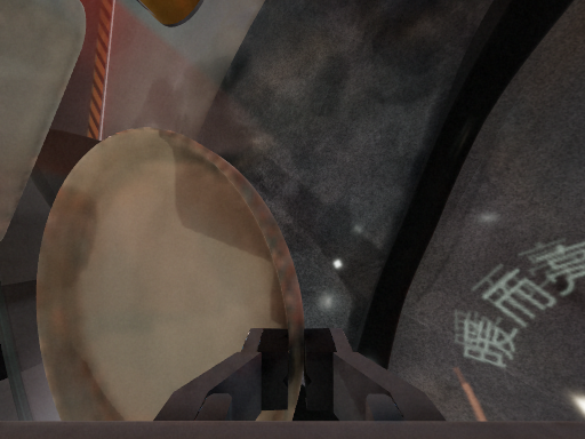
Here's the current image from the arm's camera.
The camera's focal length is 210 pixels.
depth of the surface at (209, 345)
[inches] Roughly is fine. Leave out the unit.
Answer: 4
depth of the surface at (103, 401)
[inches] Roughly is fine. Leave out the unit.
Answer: 6
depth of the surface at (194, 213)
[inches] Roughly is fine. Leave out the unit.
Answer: 4
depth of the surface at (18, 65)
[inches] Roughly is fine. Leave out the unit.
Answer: 7
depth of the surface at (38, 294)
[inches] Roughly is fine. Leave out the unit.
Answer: 6
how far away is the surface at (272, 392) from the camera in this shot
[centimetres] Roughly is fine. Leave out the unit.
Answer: 6
